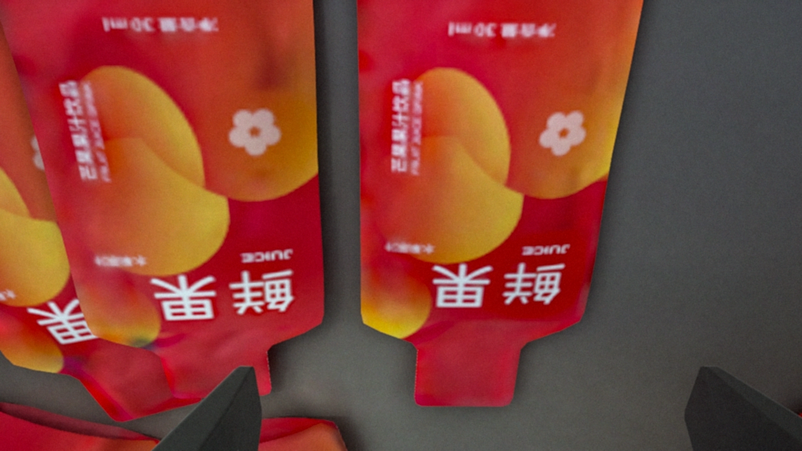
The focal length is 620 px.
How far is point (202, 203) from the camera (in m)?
0.159
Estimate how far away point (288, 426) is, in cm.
21.1
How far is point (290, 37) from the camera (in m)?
0.147
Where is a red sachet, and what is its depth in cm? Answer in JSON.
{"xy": [454, 99], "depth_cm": 15.0}
